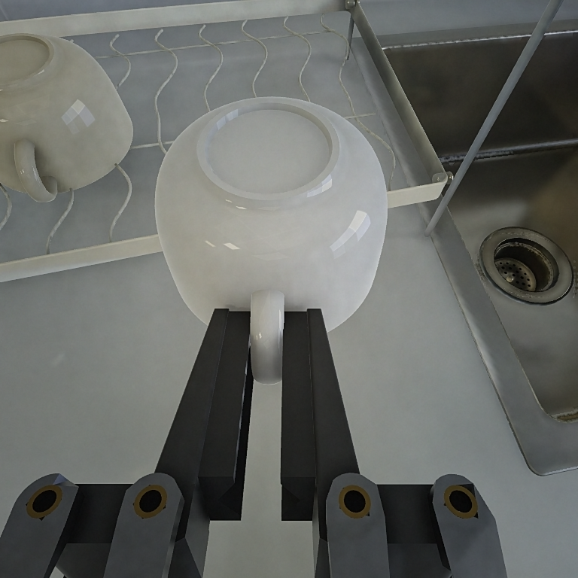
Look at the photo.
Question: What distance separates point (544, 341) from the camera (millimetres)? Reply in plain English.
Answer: Maybe 444 mm.

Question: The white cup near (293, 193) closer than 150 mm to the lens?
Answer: Yes

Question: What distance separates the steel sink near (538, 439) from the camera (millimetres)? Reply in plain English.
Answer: 229 mm.

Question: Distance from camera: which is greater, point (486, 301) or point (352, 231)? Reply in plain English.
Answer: Point (486, 301).

